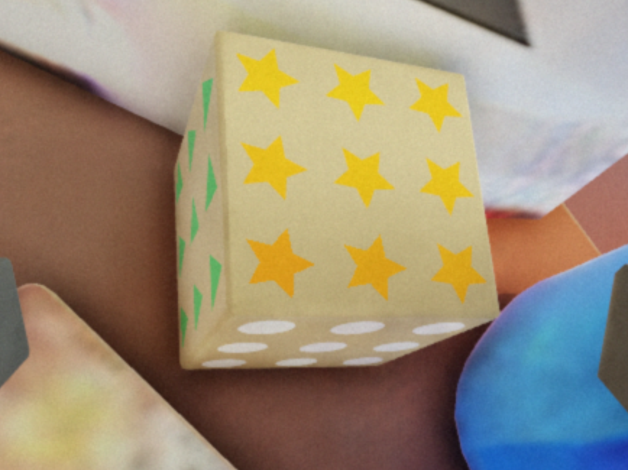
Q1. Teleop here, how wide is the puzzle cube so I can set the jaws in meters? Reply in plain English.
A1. 0.067 m

